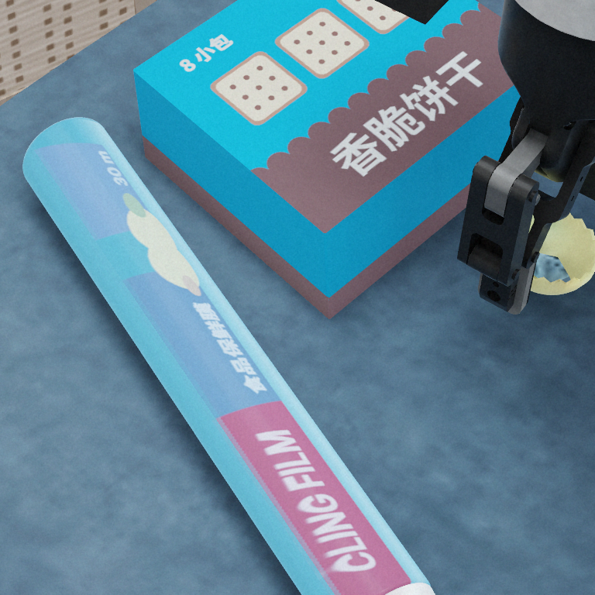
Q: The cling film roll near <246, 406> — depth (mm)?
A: Roughly 705 mm
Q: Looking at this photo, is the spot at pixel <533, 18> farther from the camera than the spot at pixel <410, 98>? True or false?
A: False
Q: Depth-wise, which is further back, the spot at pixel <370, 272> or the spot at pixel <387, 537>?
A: The spot at pixel <370, 272>
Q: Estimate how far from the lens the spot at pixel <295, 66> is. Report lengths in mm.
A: Roughly 819 mm
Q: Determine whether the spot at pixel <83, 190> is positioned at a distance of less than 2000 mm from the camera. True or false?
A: True
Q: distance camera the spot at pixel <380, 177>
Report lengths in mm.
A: Roughly 777 mm
